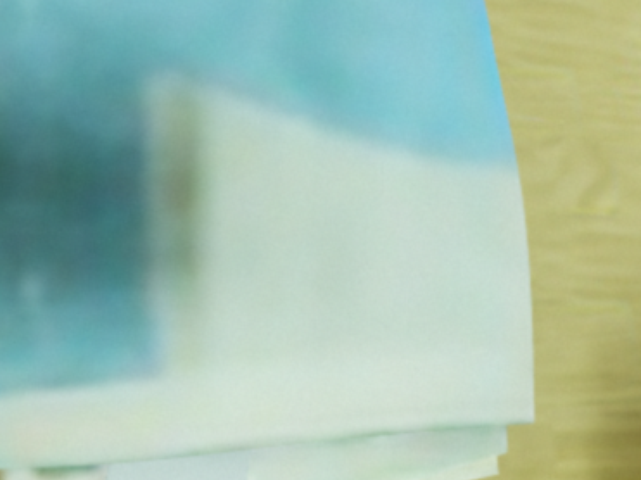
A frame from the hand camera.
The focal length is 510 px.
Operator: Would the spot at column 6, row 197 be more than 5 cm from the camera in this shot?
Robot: Yes.
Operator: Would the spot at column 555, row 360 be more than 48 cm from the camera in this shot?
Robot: No.
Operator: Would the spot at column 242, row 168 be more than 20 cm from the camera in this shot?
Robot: No.
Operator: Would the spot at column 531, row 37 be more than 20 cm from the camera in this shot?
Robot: Yes.
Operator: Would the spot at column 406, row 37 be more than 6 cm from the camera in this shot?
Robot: Yes.
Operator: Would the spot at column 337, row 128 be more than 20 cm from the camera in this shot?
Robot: No.
